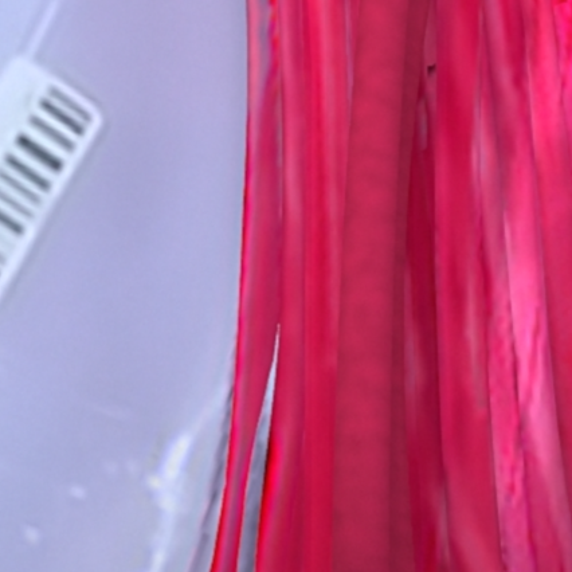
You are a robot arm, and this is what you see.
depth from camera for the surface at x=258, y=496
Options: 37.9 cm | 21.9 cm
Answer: 21.9 cm
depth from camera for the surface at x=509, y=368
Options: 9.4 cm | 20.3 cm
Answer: 20.3 cm
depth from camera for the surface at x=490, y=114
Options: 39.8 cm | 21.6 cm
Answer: 21.6 cm
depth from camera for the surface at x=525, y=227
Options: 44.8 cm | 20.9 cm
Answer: 20.9 cm
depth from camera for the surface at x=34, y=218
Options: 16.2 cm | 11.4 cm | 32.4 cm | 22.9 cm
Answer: 22.9 cm
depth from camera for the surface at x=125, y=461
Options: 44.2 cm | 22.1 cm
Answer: 22.1 cm
